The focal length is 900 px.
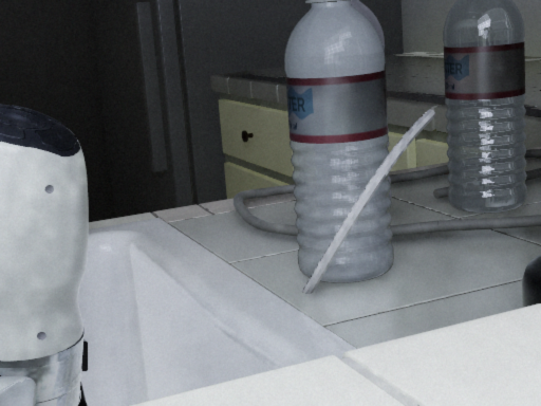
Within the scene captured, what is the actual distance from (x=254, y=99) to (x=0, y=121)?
168.6 cm

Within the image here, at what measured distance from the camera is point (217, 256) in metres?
0.67

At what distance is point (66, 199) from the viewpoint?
1.634 ft

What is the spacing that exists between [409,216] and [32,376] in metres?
0.35

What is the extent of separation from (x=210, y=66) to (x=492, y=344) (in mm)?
2209

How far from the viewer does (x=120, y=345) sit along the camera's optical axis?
0.78 metres

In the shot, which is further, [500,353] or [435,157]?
[435,157]

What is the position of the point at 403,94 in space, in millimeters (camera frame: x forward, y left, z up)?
(1602, -235, 192)

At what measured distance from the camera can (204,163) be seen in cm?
243.7

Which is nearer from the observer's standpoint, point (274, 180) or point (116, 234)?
point (116, 234)

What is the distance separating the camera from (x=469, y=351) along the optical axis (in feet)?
0.76

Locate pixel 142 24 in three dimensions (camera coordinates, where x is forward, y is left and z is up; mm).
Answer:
(2345, 333, 462)

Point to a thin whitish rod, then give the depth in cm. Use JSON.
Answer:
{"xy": [344, 232], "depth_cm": 54.7}

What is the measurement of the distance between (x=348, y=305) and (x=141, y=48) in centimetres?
190.7

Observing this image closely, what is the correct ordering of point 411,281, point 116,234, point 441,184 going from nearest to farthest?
point 411,281 → point 116,234 → point 441,184

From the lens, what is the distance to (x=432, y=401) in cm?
20.5

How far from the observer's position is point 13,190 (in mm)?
480

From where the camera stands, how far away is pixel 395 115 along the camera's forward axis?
1.54 metres

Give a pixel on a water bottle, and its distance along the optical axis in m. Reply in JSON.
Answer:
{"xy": [498, 63], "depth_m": 0.699}
